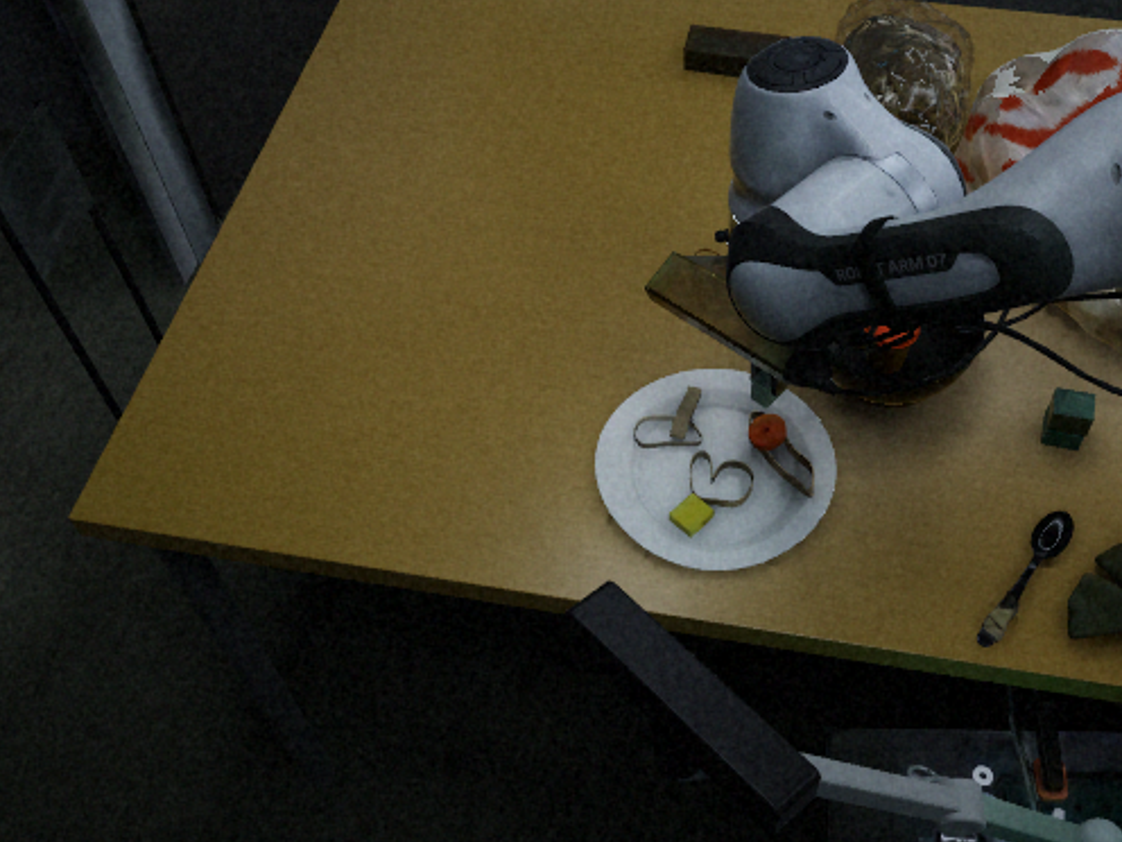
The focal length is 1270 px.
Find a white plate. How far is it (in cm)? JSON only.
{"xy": [777, 505], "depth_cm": 119.0}
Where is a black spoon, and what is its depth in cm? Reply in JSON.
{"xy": [1057, 523], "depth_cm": 116.4}
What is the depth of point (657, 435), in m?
1.239
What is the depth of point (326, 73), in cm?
156.4
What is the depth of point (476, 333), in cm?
132.1
